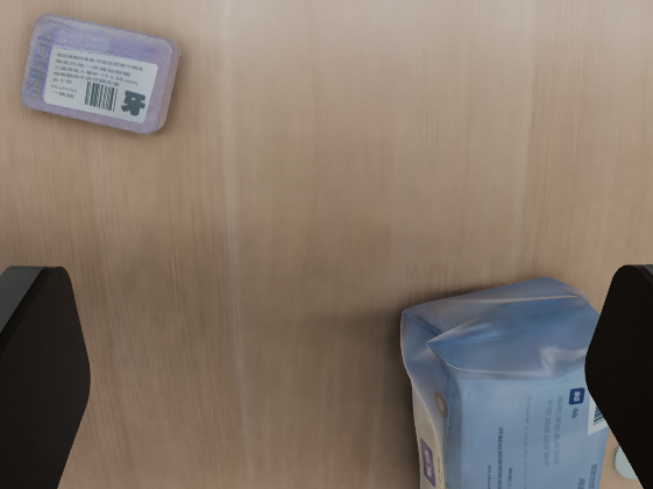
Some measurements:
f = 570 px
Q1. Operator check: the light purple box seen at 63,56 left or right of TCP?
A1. left

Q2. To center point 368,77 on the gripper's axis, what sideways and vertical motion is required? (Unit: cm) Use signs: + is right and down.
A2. (+4.4, +2.0)

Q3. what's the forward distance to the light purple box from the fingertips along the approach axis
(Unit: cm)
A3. 24.7

